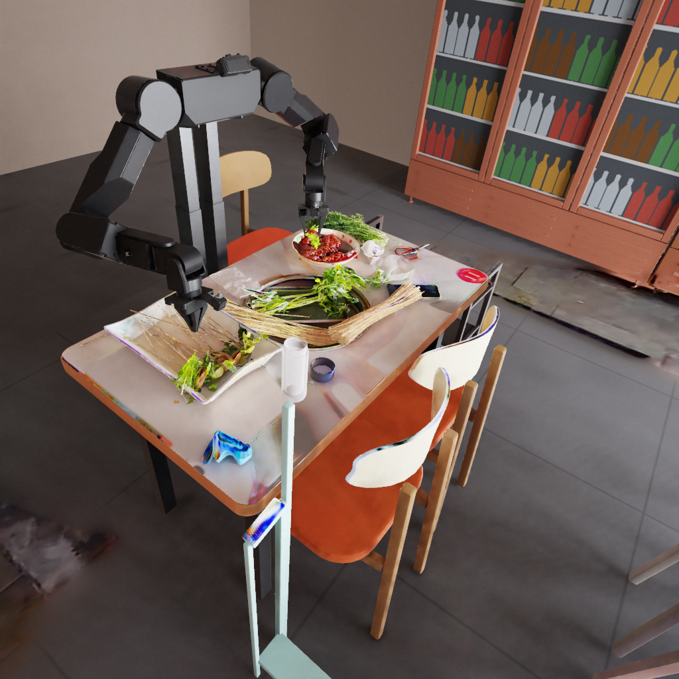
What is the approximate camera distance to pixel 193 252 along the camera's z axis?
1.124 metres

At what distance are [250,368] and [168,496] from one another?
745mm

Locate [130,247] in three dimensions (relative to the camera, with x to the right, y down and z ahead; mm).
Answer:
(-488, -215, 1156)

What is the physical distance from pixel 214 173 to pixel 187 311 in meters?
0.656

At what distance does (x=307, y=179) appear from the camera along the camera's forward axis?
158.8cm

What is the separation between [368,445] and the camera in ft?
4.950

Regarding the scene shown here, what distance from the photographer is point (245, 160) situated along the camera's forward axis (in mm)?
2320

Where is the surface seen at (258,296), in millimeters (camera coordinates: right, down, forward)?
(-255, -135, 1564)

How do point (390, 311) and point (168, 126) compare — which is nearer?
point (168, 126)

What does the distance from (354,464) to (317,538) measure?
32.3cm

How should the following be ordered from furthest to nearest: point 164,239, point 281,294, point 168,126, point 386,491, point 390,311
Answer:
1. point 281,294
2. point 390,311
3. point 386,491
4. point 168,126
5. point 164,239

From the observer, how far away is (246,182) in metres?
2.389

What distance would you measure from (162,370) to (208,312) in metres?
0.271

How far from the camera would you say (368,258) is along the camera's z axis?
174.0 centimetres

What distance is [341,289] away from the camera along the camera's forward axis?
5.030 ft

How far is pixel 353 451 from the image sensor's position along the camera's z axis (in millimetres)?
1489

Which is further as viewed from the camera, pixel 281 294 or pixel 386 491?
pixel 281 294
